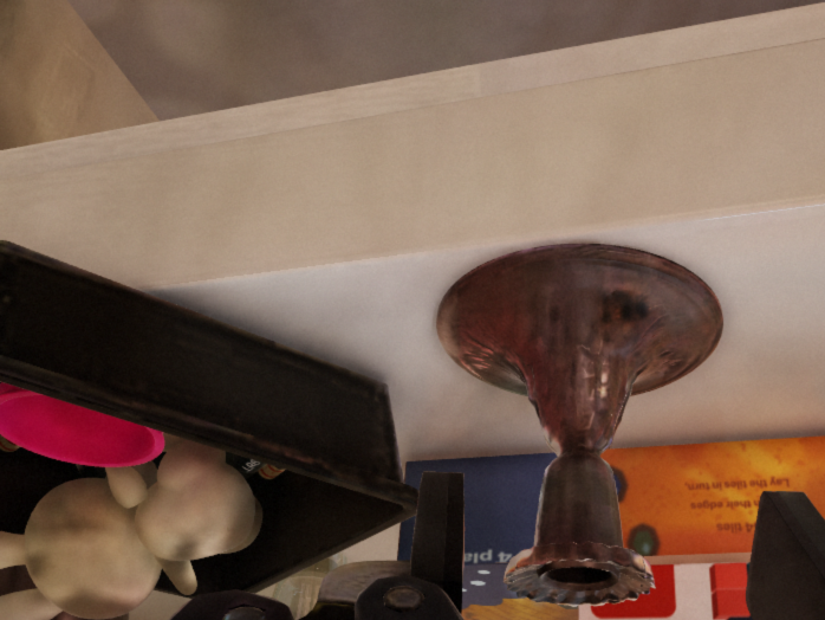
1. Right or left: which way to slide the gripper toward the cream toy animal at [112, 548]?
left
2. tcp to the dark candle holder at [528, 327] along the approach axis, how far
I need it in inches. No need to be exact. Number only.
6
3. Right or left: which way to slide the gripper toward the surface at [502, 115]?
left
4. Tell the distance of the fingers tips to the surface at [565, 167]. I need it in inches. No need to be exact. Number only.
6
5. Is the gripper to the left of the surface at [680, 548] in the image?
Yep.
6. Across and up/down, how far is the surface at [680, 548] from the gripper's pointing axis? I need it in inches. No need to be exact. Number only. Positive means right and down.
2, 4
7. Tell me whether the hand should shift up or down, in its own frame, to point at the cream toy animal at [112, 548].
down
